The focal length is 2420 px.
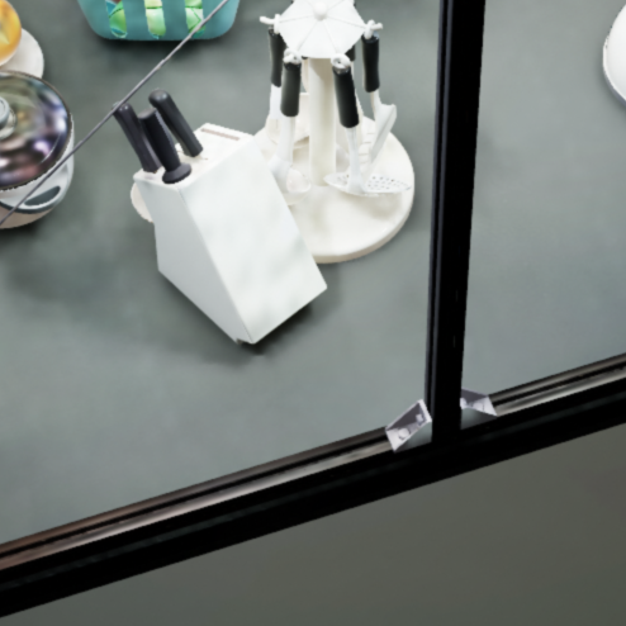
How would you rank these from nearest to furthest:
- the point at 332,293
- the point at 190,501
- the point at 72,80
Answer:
the point at 190,501 < the point at 332,293 < the point at 72,80

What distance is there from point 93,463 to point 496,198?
0.375 meters

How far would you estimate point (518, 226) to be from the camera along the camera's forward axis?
1.825 metres

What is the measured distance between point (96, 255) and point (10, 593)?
0.931 ft

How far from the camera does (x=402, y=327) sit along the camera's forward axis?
177.5 cm

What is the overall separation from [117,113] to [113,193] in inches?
6.24

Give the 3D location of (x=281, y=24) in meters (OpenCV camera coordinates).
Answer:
(-0.022, -0.202, 1.688)

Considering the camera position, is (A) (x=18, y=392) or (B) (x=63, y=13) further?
(B) (x=63, y=13)

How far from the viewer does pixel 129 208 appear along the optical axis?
1839 mm

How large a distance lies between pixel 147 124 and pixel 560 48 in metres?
0.411

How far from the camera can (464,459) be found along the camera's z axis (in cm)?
173.1

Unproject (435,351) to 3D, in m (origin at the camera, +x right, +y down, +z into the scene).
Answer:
(0.082, 0.026, 1.614)

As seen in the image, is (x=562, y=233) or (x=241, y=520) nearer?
(x=241, y=520)

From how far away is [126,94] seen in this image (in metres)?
1.903

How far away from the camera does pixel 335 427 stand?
67.98 inches

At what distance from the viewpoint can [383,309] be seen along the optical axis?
5.852ft

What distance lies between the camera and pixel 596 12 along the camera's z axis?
1.944 metres

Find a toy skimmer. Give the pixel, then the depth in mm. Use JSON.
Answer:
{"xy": [355, 185], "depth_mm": 1764}

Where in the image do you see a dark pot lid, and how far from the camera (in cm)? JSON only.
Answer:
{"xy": [27, 129], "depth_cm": 179.3}
